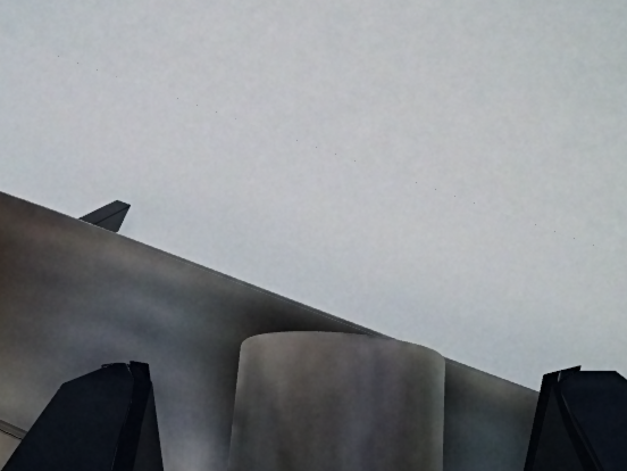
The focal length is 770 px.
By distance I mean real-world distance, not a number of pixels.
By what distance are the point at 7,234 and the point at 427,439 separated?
0.079 meters

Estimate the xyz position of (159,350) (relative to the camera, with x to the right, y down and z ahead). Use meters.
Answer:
(-0.025, 0.019, 0.124)

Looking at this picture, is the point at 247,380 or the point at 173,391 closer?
the point at 247,380

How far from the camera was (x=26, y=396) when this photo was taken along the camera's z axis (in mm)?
122

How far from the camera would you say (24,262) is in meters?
0.128

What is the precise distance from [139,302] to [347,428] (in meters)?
0.049

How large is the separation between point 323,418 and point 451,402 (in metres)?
0.037

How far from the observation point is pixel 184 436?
12.0 centimetres

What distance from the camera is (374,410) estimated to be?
0.307ft

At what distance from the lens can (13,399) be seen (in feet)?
0.398

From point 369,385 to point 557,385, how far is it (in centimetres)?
2.4

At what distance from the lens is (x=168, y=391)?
122 millimetres

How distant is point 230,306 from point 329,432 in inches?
1.57

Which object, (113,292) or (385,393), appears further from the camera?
(113,292)

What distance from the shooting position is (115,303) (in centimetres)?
12.7

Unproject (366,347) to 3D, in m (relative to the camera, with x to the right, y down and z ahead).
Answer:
(0.007, 0.014, 0.096)

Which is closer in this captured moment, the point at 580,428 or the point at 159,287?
the point at 580,428

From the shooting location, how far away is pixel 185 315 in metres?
0.126

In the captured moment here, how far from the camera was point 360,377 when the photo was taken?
0.094 meters

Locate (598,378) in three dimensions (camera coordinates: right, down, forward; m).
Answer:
(0.036, 0.018, 0.098)
